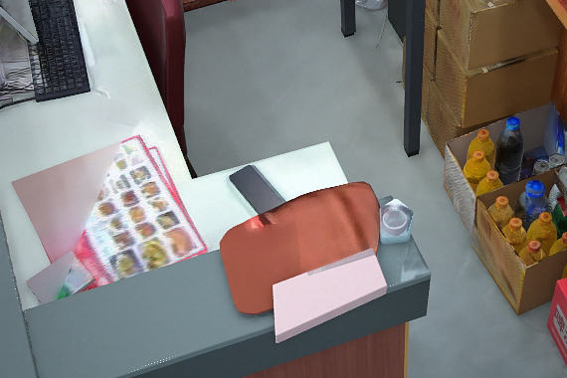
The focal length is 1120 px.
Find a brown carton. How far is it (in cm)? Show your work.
Location: (492, 85)
Opposite edges: (435, 76), (550, 94)
Size in pixels = sqrt((550 - 435)**2 + (94 - 76)**2) = 116 px
True size ~ 36.9 cm
Depth = focal length * true size / size in pixels = 1120 * 36.9 / 116 = 356.3 cm
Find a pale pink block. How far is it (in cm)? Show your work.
Location: (358, 279)
Opposite edges: (274, 314), (379, 266)
Size in pixels = sqrt((379 - 274)**2 + (314 - 266)**2) = 115 px
True size ~ 22.9 cm
Depth = focal length * true size / size in pixels = 1120 * 22.9 / 115 = 223.0 cm
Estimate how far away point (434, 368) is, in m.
3.303
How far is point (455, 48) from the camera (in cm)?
342.1
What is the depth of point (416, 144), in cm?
376.0
